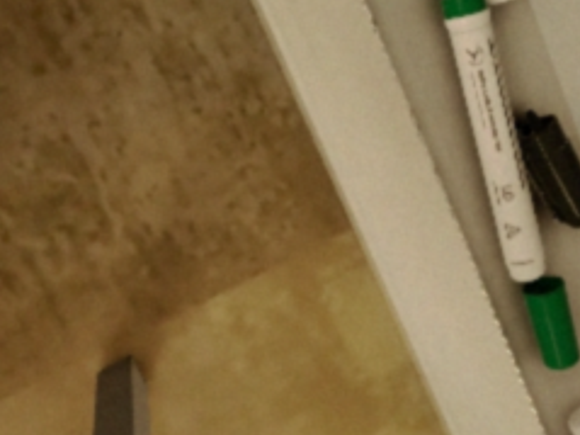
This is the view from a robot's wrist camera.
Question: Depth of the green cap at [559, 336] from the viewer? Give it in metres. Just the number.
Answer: 0.326

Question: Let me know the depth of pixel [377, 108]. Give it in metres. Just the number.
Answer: 0.765

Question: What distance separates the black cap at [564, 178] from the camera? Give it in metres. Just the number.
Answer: 0.313

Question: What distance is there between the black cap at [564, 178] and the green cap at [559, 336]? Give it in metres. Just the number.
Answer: 0.058

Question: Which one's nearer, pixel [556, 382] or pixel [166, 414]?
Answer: pixel [556, 382]

